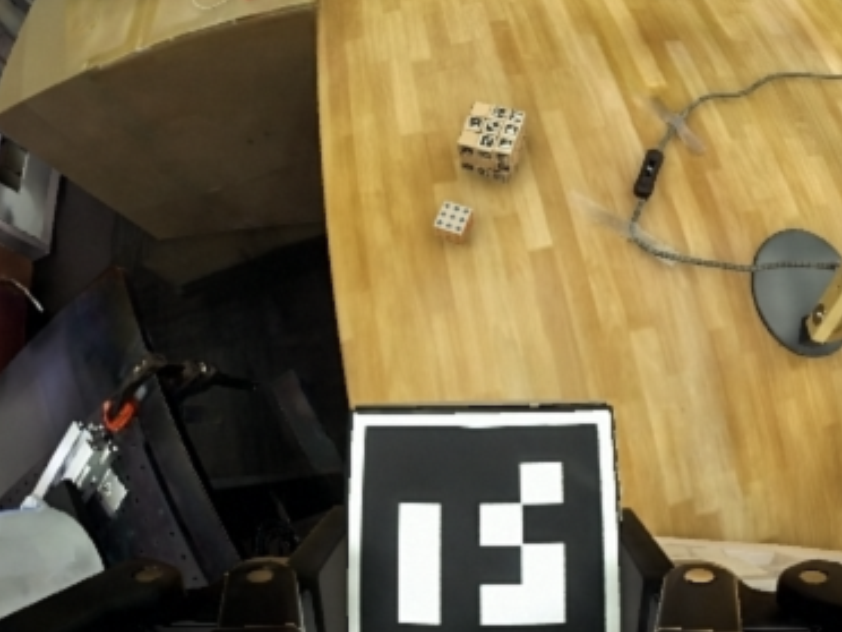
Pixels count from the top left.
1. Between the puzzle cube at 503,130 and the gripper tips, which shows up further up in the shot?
The puzzle cube at 503,130.
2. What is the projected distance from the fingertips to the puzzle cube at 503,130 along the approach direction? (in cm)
Around 36.5 centimetres.
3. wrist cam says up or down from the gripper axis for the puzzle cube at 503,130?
Up.
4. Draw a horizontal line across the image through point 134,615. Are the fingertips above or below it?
Above.
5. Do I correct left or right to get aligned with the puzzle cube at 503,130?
Right.
